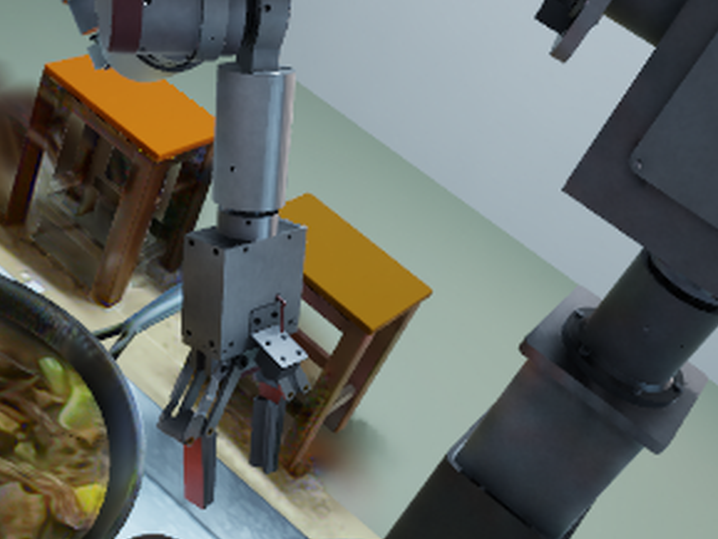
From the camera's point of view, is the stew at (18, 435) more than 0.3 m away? yep
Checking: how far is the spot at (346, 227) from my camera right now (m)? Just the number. 2.080
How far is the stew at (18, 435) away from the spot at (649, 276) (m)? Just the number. 0.589
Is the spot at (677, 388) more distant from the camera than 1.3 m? nope
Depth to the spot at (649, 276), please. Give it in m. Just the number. 0.943
